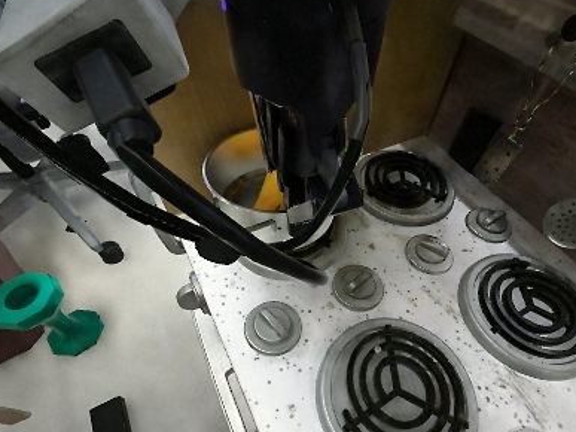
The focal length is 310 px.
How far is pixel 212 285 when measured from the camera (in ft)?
1.037

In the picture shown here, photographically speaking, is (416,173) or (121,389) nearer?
(416,173)

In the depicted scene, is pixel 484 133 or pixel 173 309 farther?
pixel 173 309

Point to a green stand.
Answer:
[40, 298]

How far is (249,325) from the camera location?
0.912 ft

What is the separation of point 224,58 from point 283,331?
0.239 meters

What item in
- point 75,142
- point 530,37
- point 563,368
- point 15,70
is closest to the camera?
point 15,70

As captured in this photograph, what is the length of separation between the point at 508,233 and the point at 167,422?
0.805m

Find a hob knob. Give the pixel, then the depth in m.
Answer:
[429, 253], 0.323 m

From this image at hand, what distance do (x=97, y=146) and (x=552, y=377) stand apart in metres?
1.606

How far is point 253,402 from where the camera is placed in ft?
0.779

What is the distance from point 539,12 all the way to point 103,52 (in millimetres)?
372

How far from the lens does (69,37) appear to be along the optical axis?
79mm

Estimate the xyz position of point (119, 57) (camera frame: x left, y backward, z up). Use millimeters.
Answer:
(38, -84, 35)

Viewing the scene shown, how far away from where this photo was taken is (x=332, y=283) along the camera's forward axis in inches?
12.13

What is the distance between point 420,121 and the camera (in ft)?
1.520

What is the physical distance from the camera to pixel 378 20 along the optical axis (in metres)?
0.141

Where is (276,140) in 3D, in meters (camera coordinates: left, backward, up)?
(0.005, -0.211, 0.043)

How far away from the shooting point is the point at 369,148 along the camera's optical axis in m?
0.453
